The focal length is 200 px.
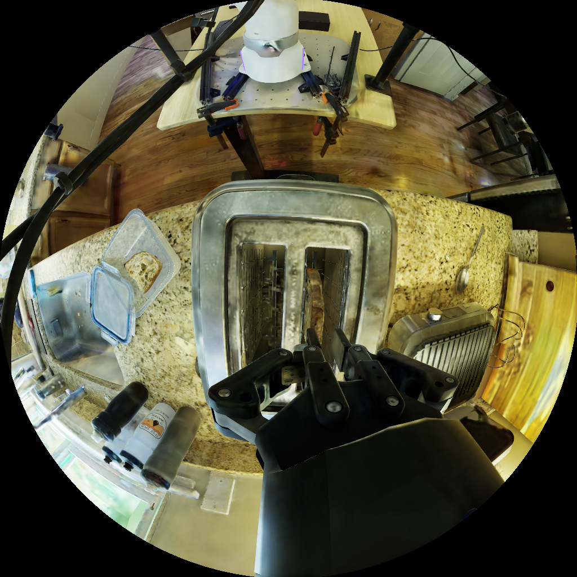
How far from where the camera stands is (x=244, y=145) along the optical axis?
2.079 ft

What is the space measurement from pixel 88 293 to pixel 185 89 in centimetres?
66.6

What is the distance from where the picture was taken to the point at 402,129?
3.432 feet

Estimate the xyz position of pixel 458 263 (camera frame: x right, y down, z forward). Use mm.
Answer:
(392, -58, 343)

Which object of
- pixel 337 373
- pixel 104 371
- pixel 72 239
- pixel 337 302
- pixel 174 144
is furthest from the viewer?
pixel 174 144

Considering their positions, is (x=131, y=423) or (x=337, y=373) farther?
(x=131, y=423)

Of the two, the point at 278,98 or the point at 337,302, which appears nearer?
the point at 337,302

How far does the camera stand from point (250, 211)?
14.7cm

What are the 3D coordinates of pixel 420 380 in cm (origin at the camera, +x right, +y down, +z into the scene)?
(7.5, 5.2, 8.8)

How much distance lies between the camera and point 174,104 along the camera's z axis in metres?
0.34

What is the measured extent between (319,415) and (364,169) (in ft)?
4.80

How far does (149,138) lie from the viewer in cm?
106.1

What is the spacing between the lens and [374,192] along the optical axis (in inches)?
5.88

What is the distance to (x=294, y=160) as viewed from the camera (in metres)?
1.13

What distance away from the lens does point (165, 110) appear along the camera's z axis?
34.7 centimetres

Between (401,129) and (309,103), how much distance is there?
135.0 cm
